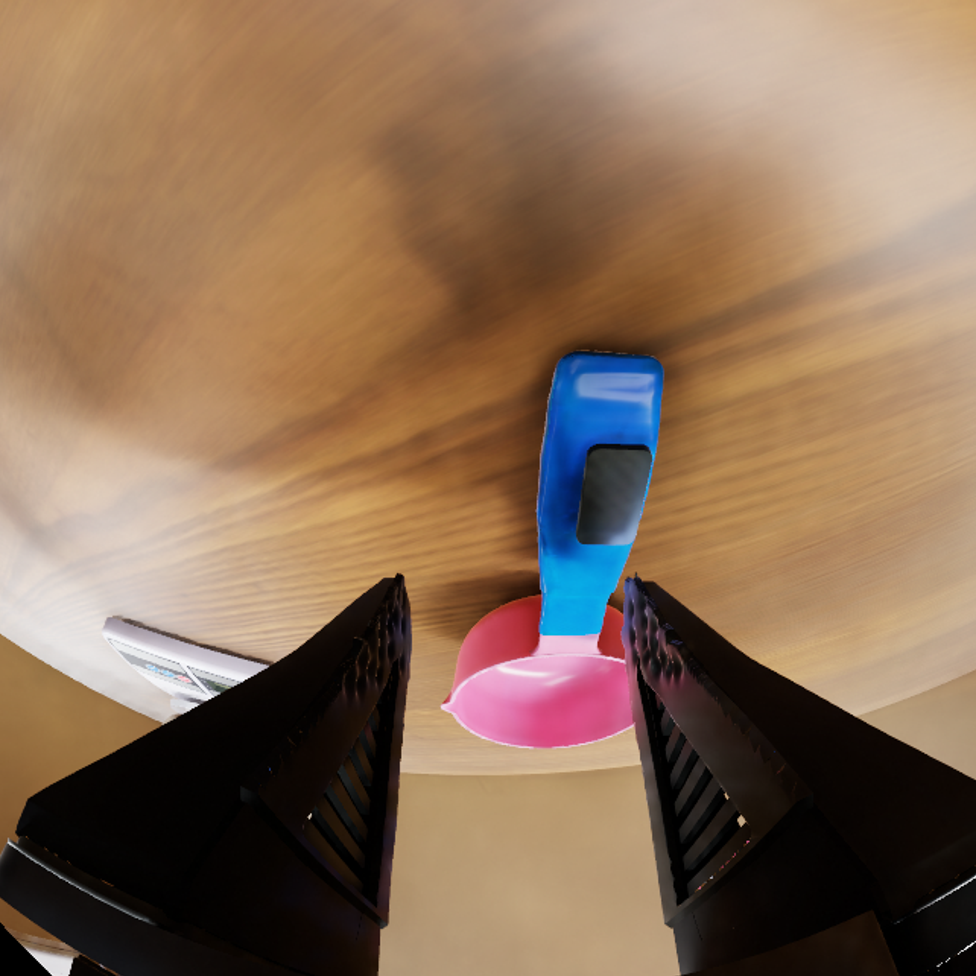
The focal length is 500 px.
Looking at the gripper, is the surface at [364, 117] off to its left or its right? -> Left
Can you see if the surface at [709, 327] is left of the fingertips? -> Nope
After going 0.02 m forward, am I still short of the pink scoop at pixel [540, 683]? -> Yep
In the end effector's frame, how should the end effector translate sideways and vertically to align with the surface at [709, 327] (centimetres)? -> 4 cm right and 5 cm up
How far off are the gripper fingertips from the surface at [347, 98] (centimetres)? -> Approximately 10 cm
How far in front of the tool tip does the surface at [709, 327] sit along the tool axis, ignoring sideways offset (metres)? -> Approximately 0.02 m
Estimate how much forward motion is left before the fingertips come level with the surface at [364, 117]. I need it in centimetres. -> Approximately 1 cm
